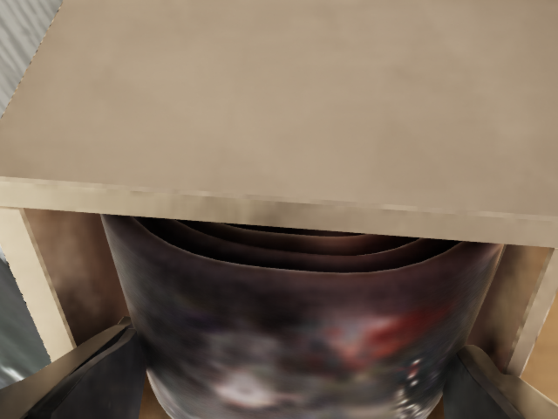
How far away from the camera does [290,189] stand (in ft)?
0.32

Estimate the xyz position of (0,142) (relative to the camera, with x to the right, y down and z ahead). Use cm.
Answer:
(-3.8, -0.9, 10.4)

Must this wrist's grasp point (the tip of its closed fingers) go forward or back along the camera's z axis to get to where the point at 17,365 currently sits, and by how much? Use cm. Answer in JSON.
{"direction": "forward", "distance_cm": 10.8}

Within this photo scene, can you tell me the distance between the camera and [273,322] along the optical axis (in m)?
0.11

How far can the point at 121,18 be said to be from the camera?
123mm

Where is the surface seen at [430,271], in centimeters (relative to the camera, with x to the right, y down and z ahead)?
(2.0, 0.8, 10.3)

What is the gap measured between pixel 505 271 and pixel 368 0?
0.05 metres

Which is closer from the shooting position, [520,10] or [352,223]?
[352,223]

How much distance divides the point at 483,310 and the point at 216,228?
0.181 ft

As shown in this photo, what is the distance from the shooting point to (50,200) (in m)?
0.10

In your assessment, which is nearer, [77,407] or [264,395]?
[77,407]

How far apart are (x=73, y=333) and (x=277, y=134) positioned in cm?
5.2

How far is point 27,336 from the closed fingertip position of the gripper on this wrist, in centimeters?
12.4

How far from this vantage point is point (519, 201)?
96 millimetres

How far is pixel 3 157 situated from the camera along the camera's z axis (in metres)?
0.10

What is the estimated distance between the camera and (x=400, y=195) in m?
0.10

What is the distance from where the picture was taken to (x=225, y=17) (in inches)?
4.85

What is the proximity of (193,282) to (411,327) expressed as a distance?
0.03 m

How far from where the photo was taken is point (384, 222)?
9.7 centimetres

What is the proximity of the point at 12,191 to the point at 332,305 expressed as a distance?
45mm

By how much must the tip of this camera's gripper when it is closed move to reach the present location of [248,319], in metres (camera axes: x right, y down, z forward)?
(-0.006, -0.005, -0.028)

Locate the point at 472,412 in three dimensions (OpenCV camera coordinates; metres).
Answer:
(0.030, 0.031, 0.118)

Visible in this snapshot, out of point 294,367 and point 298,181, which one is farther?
point 294,367

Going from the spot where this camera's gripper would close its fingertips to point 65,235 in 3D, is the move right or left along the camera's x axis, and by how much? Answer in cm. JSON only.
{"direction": "left", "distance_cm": 3.6}

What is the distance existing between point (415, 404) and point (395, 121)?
0.196 ft
